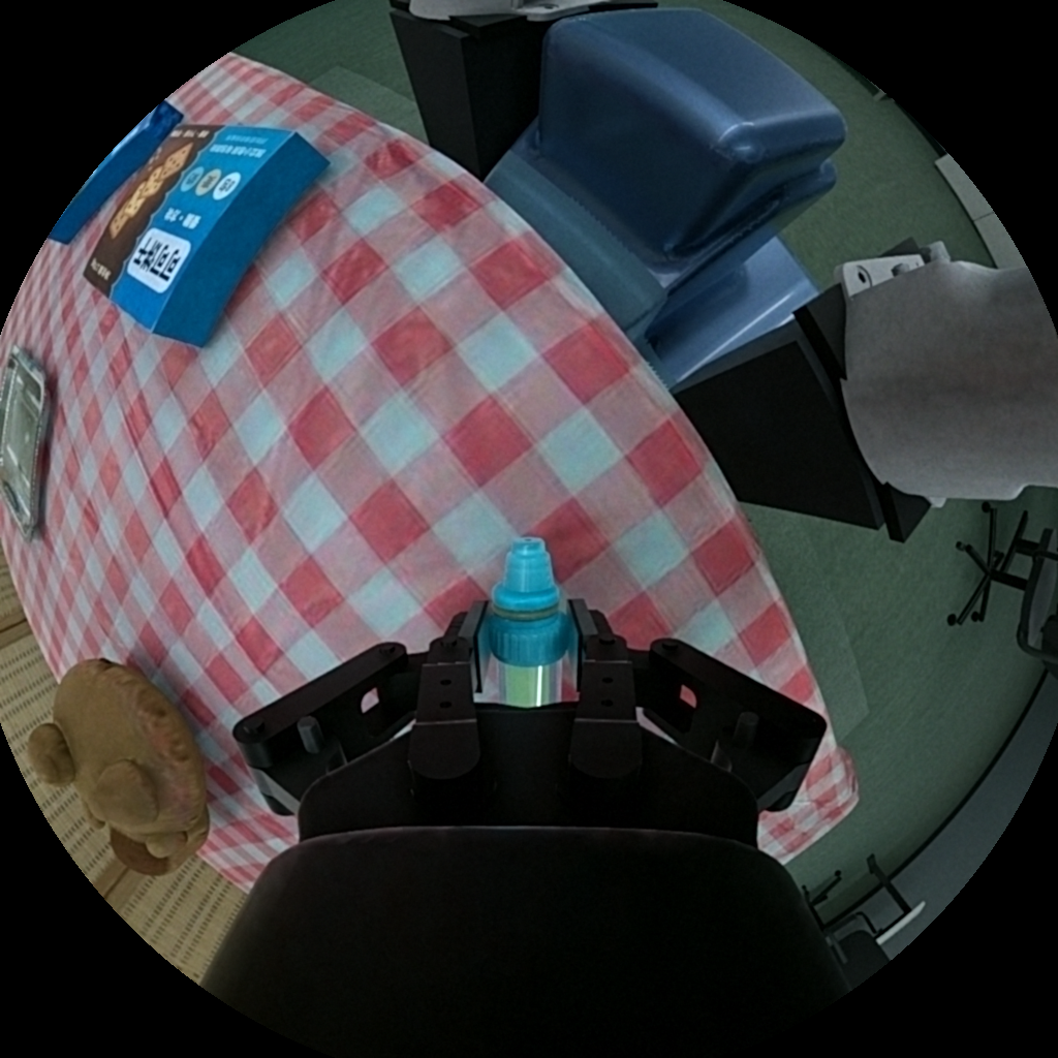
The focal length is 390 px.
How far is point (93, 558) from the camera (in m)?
0.18
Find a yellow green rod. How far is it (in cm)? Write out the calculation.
Location: (517, 609)
Endpoints: (488, 621), (569, 621)
Apparent span = 569 - 488 = 81 px
Physical span ≈ 3.0 cm
Depth = focal length · physical span / apparent span = 390 · 3.0 / 81 = 14.4 cm
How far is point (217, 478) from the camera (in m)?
0.18
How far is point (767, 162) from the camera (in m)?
0.14
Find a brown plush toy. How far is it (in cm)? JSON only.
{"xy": [146, 738], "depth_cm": 13.6}
